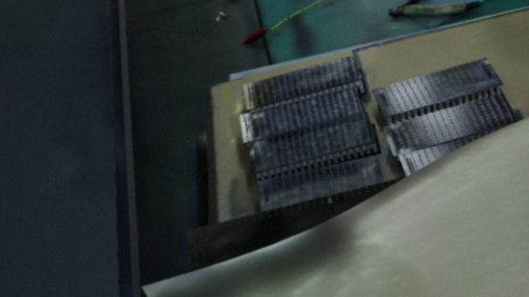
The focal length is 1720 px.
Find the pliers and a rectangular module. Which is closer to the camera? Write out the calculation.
Pliers: at (461, 7), depth ≈ 214.7 cm
Rectangular module: at (449, 81), depth ≈ 189.3 cm
Comparison: 189.3 < 214.7
Closer to the camera: rectangular module
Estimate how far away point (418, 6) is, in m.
2.169
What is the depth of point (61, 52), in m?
2.265
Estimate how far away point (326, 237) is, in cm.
150.3
